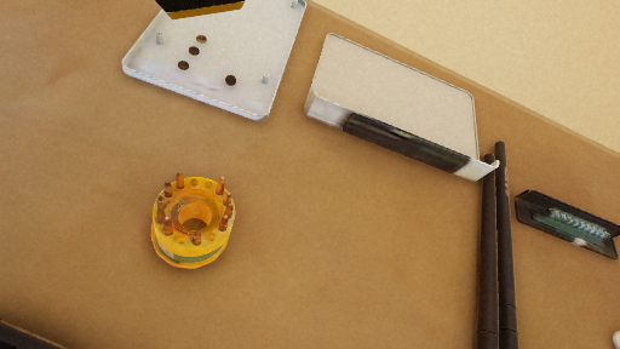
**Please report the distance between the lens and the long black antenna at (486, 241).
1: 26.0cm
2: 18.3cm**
1

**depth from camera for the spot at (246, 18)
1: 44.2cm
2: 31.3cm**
2

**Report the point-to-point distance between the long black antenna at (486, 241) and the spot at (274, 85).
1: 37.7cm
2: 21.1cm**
2

